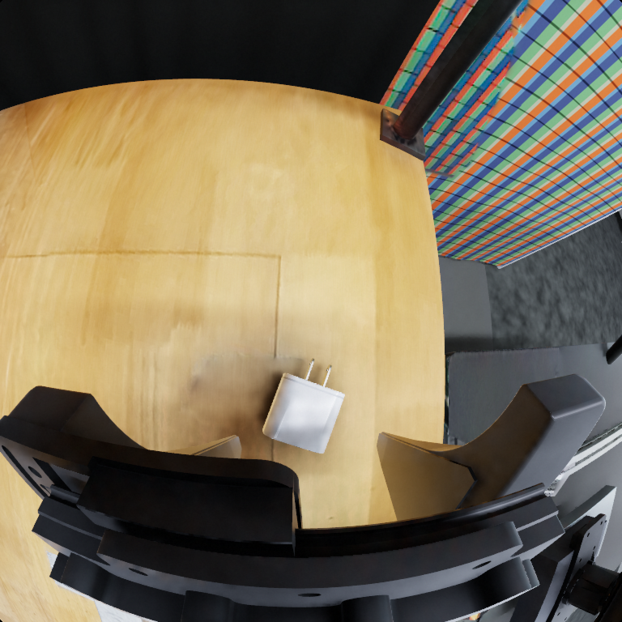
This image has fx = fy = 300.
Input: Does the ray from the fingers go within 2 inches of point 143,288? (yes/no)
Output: no
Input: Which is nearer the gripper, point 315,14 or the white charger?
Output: white charger
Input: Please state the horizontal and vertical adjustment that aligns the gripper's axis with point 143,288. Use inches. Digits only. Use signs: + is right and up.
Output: (-4.8, 2.1)
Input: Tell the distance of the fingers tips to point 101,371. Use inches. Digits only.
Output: 6.3
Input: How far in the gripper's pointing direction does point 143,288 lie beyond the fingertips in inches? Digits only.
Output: 3.5
